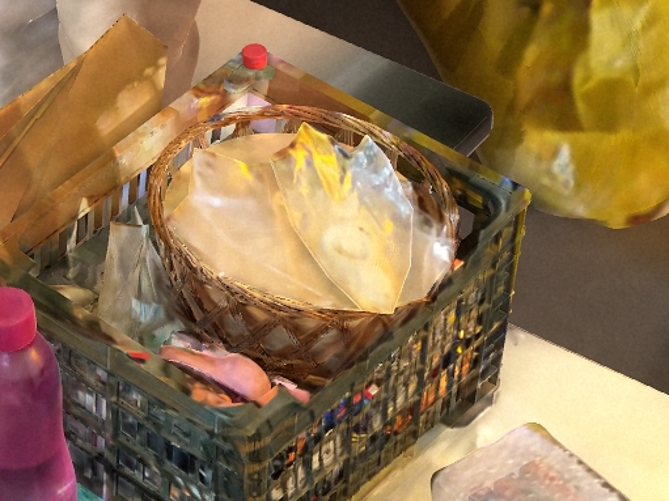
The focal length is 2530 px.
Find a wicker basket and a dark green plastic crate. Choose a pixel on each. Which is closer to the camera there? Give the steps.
Wicker basket: at (401, 148), depth ≈ 231.5 cm
Dark green plastic crate: at (262, 459), depth ≈ 208.1 cm
Compare the depths: 208.1 < 231.5
Closer to the camera: dark green plastic crate
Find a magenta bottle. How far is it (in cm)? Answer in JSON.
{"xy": [43, 468], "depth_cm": 220.3}
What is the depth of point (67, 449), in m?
2.24
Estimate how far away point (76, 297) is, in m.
2.25
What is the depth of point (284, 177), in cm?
221.1
